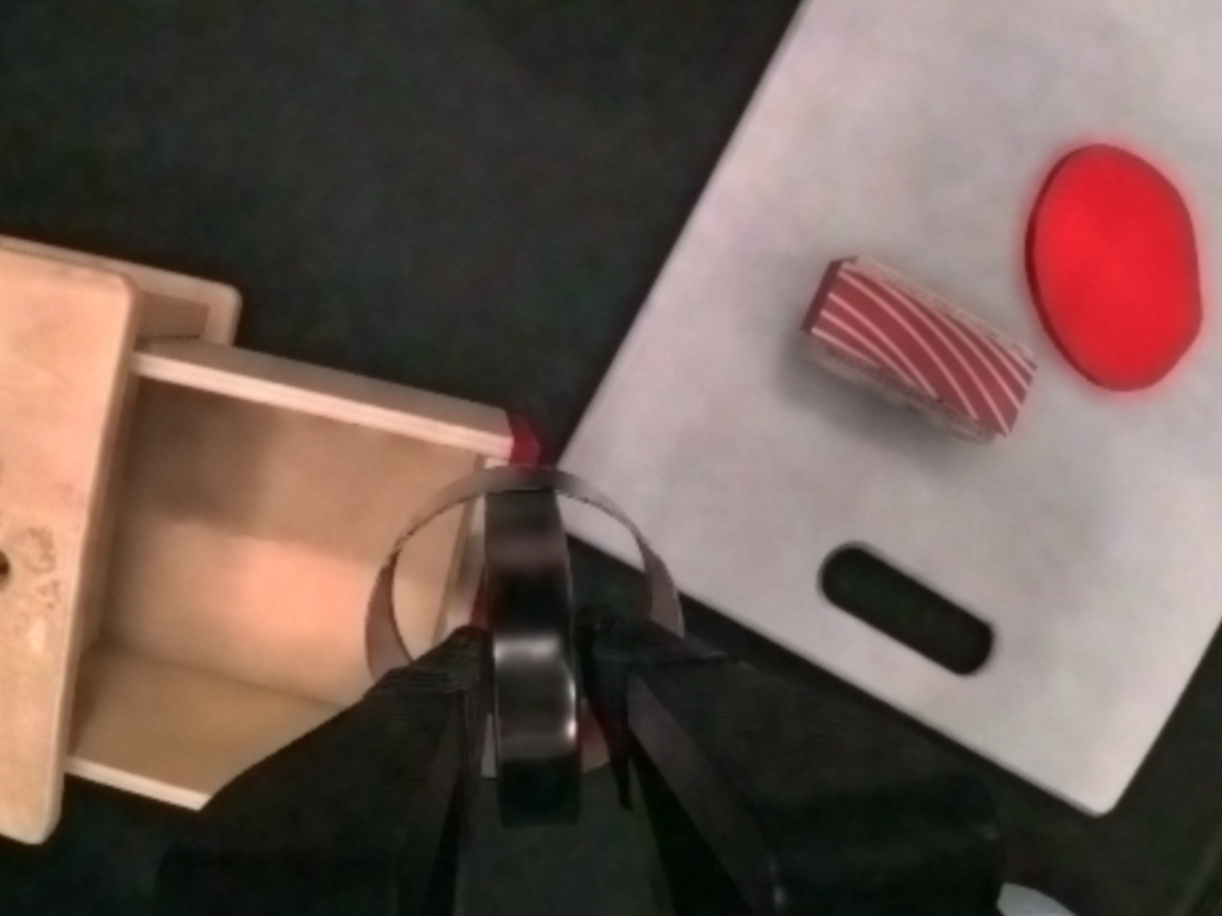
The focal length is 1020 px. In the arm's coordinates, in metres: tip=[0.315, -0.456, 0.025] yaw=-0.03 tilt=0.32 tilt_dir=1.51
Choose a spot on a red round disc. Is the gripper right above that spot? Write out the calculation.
Red round disc: at (1114, 326)
Going straight down, the gripper lands at: (510, 523)
Gap right in the image ≈ 0.222 m
Gap up in the image ≈ 0.039 m
Image right, in the arm's axes = (cos(yaw), sin(yaw)) = (cos(-0.03), sin(-0.03)) = (1.000, -0.030)
Image up, in the arm's axes = (-sin(yaw), cos(yaw)) = (0.030, 1.000)
Move = gap right × image right + gap up × image up = 0.222 × (1.000, -0.030) + 0.039 × (0.030, 1.000) = (0.223, 0.032) m
New position = tip + move = (0.315, -0.456) + (0.223, 0.032) = (0.538, -0.424) m
Length of the move = √(0.223² + 0.032²) = 0.225 m
Lined up (within 0.02 m)? 0.225 ≥ 0.02, so no
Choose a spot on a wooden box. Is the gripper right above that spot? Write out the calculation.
Wooden box: at (3, 472)
Going straight down, the gripper lands at: (510, 523)
Gap right in the image ≈ -0.119 m
Gap up in the image ≈ 0.023 m
Image right, in the arm's axes = (cos(yaw), sin(yaw)) = (cos(-0.03), sin(-0.03)) = (1.000, -0.030)
Image up, in the arm's axes = (-sin(yaw), cos(yaw)) = (0.030, 1.000)
Move = gap right × image right + gap up × image up = -0.119 × (1.000, -0.030) + 0.023 × (0.030, 1.000) = (-0.118, 0.027) m
New position = tip + move = (0.315, -0.456) + (-0.118, 0.027) = (0.197, -0.429) m
Length of the move = √((-0.118)² + 0.027²) = 0.121 m
Lined up (within 0.02 m)? 0.121 ≥ 0.02, so no
